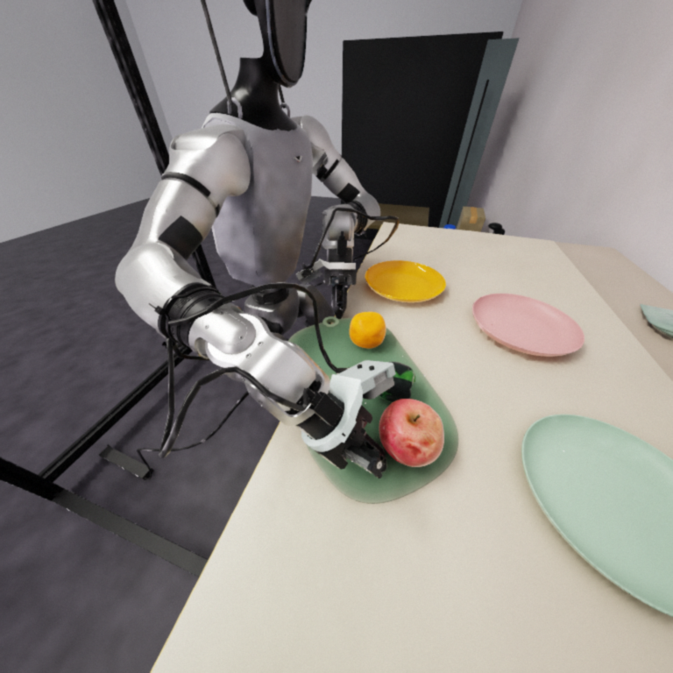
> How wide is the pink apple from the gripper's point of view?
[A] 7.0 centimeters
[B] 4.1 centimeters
A
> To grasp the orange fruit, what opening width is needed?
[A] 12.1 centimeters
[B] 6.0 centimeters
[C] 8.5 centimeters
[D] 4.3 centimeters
B
